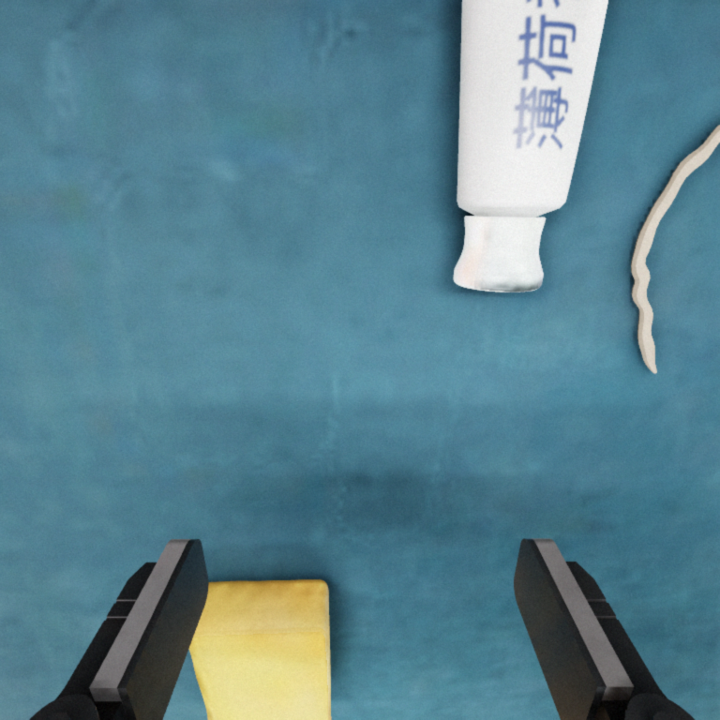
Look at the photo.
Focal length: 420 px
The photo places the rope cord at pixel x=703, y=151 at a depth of fourteen centimetres.
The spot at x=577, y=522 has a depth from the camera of twenty-one centimetres.
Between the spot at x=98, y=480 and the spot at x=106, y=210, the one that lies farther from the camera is the spot at x=98, y=480.
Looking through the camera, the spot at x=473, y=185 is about thirteen centimetres away.
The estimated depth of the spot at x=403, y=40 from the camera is fourteen centimetres.
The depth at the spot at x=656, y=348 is eighteen centimetres.
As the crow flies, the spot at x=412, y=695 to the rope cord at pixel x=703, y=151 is thirty-two centimetres.
